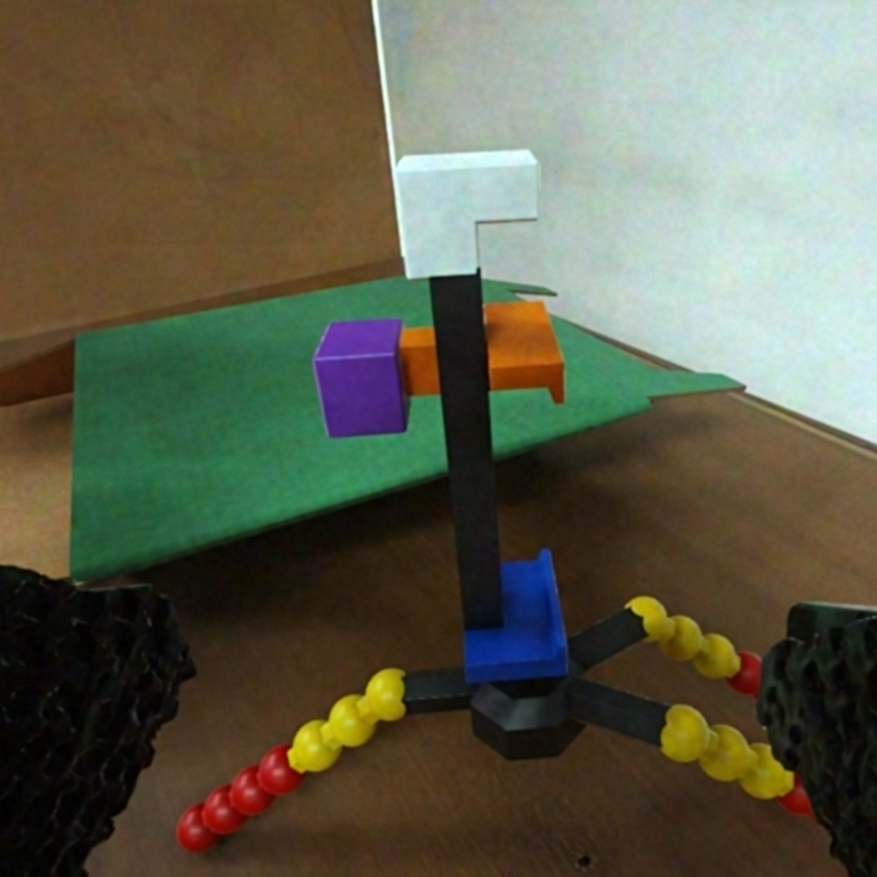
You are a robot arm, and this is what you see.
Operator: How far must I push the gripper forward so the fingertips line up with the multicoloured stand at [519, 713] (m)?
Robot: 0.085 meters
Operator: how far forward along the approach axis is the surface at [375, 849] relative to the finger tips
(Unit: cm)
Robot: 10.8 centimeters
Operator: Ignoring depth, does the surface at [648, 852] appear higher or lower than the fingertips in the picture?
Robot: lower
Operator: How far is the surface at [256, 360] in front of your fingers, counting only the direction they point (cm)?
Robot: 27.7 centimeters
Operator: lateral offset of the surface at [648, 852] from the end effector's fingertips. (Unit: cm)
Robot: 4.3 centimeters right
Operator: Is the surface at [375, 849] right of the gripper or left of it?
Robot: left
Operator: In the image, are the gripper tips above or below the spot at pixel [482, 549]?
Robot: below
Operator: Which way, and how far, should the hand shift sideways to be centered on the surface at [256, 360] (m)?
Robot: 0.125 meters left
